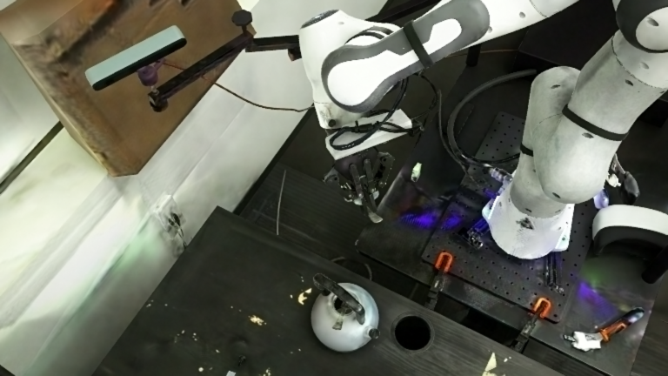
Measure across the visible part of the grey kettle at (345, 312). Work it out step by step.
True size ≈ 13.5 cm
Endpoints: (345, 283), (345, 352)
Apparent size = 352 − 283 = 69 px
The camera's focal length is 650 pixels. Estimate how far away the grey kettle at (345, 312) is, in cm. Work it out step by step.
Depth = focal length × true size ÷ apparent size = 650 × 13.5 ÷ 69 = 127.2 cm
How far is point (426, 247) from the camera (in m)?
1.390
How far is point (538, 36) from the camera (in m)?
1.611
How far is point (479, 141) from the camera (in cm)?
155.3
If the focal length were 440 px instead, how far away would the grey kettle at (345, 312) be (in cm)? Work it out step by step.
Depth = focal length × true size ÷ apparent size = 440 × 13.5 ÷ 69 = 86.1 cm
